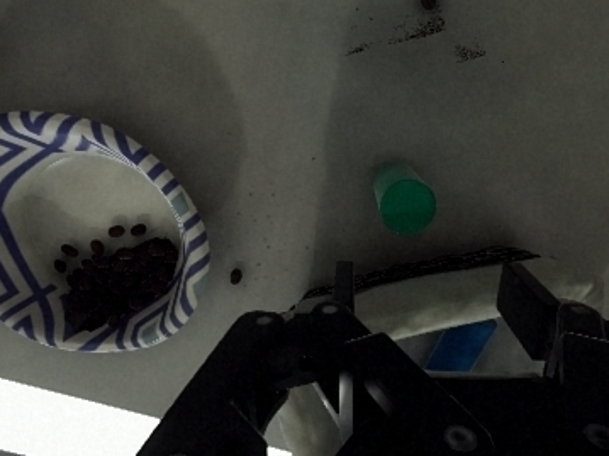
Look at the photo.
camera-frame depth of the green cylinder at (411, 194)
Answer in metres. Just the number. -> 0.201
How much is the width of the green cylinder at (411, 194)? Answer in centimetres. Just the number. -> 2.7
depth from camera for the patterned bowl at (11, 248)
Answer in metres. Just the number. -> 0.252
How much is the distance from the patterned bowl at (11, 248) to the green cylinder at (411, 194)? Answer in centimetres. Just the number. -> 25.3
